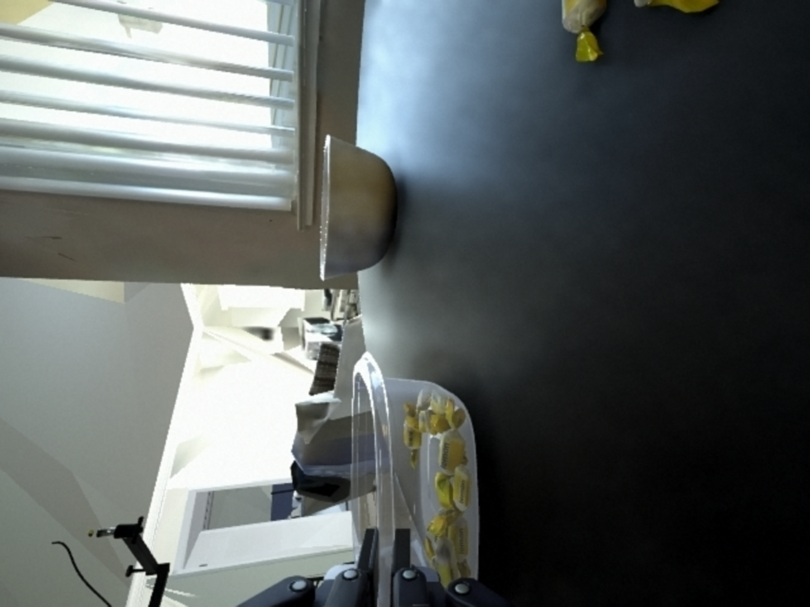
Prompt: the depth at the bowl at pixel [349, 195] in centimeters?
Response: ~36.1 centimetres

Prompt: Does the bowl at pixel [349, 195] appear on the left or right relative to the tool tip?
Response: left

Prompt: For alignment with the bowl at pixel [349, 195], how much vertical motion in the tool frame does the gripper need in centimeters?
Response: 24.3 centimetres up

